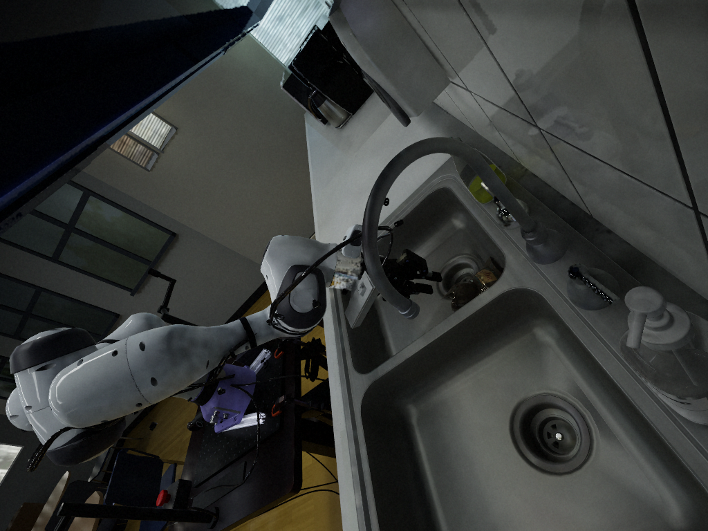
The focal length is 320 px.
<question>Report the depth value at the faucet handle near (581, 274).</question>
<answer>40.5 centimetres</answer>
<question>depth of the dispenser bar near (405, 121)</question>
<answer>65.1 centimetres</answer>
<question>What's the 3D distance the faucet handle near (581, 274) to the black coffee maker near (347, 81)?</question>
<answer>144.9 centimetres</answer>
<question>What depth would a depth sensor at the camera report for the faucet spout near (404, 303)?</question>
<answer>38.9 centimetres</answer>
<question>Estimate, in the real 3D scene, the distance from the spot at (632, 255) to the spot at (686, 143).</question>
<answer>30.9 centimetres</answer>
